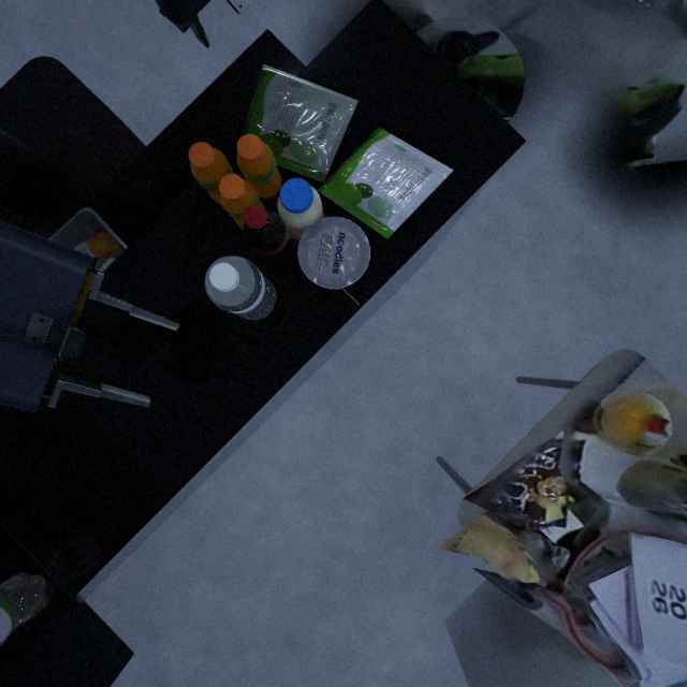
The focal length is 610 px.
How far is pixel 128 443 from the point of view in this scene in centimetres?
89.7

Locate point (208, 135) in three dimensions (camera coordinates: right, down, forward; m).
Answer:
(-0.293, -0.452, 1.321)

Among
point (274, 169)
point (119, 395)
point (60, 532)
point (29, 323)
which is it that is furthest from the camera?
point (60, 532)

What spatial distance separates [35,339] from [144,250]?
38.1cm

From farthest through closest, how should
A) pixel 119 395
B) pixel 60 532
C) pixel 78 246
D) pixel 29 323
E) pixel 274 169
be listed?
pixel 78 246 → pixel 60 532 → pixel 274 169 → pixel 119 395 → pixel 29 323

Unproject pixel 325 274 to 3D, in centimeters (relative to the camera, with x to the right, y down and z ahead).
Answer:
(-2.3, -9.0, 79.3)

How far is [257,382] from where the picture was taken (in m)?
0.899

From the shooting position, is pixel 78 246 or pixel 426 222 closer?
pixel 426 222

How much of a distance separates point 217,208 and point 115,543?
1.697ft

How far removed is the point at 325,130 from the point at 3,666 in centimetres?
91.0

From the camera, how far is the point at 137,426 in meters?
0.898

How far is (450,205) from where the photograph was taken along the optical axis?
0.905 metres

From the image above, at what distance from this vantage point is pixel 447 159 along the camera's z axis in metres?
0.907

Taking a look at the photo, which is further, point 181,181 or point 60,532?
point 181,181

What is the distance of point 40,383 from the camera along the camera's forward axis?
56.1 centimetres

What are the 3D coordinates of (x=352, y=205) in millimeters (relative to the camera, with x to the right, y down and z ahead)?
(13, -199, 878)

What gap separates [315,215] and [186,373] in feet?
1.013

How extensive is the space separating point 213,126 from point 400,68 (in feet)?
1.822

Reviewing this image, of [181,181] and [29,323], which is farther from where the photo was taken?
[181,181]

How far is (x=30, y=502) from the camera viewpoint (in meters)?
0.895

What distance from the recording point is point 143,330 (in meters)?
0.902

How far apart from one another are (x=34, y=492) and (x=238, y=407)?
326 mm

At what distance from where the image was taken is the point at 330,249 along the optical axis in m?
0.794
